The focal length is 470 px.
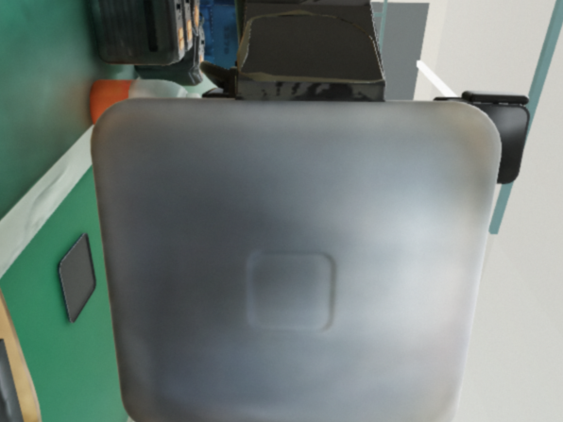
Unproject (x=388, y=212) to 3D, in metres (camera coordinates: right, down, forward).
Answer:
(0.020, 0.000, 0.088)

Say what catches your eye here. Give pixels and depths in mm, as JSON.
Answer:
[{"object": "rounded square panel", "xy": [226, 313], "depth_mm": 95}]

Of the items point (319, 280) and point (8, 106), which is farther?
point (8, 106)

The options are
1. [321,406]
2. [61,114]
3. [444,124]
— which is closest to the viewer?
[444,124]

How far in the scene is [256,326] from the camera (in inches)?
3.79

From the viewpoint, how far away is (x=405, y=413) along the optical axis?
102mm

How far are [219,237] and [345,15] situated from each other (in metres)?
0.05

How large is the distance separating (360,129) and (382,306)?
36mm

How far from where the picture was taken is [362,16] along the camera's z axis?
9.3cm

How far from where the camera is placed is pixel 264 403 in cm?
10.2

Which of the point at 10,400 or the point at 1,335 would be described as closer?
the point at 10,400

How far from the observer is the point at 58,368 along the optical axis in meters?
0.47

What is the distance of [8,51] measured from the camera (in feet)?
1.17

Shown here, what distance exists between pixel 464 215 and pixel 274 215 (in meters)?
0.04

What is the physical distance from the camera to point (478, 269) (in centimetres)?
9.1

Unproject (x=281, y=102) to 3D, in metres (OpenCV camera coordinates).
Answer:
(0.000, -0.019, 0.082)

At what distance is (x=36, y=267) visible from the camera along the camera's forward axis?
421 mm

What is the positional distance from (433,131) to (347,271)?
3.0cm
